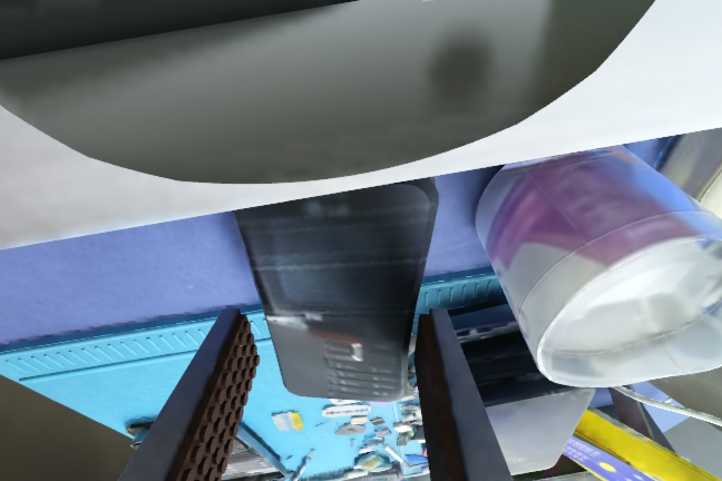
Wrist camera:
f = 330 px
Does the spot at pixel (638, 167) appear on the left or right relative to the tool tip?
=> right
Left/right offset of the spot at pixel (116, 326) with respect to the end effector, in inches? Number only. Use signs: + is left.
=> 5.0
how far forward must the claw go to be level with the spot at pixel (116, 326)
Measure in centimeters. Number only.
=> 5.7
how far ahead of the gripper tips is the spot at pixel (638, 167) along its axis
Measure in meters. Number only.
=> 0.036
